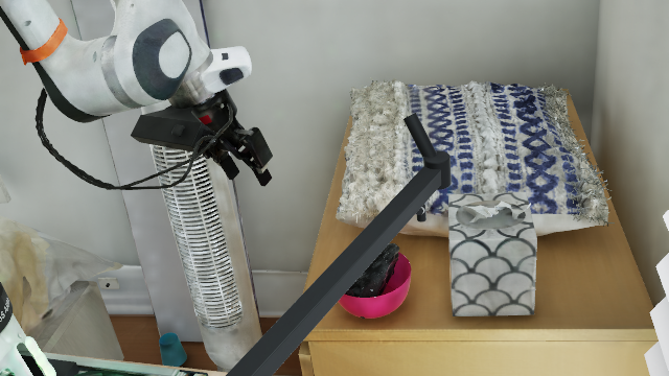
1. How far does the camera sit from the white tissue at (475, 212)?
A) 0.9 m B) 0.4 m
A
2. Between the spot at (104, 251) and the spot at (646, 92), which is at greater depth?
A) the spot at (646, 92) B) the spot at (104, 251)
B
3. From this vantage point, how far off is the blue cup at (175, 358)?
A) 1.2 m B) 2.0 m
B
